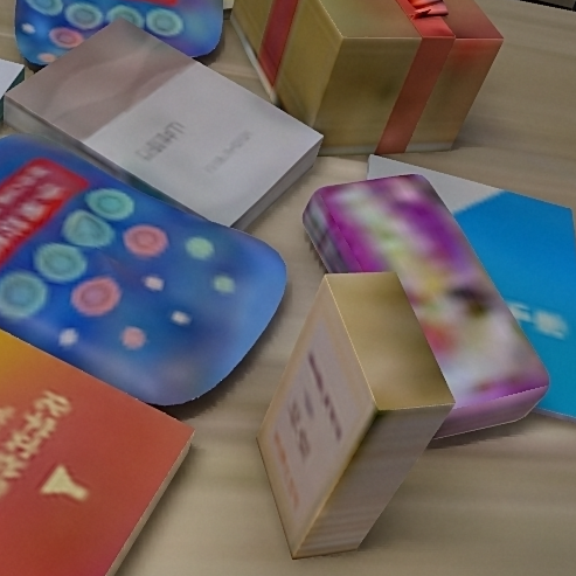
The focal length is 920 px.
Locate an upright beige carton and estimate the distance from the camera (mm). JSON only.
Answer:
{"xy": [319, 449], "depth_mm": 505}

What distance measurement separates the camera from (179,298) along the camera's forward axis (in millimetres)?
632

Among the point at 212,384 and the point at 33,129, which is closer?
the point at 212,384

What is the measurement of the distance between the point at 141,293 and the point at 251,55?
0.359 meters

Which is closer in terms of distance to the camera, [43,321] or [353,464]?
[353,464]

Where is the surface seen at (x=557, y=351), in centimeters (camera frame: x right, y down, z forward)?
(21.1, 5.0, 72.4)

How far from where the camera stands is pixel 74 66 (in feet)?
2.536

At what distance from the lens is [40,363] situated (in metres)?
0.565

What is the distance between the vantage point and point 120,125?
0.739 meters

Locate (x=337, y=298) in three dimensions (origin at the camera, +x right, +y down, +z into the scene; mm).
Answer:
(25, 6, 481)

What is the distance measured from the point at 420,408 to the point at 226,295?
0.231 meters

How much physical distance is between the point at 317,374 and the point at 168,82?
378 millimetres

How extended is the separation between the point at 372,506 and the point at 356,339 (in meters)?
0.114

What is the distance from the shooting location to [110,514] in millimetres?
506

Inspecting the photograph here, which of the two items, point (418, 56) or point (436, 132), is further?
point (436, 132)

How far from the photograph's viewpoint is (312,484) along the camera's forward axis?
0.516 meters

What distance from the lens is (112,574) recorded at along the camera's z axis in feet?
1.657

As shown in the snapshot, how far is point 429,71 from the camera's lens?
792 mm
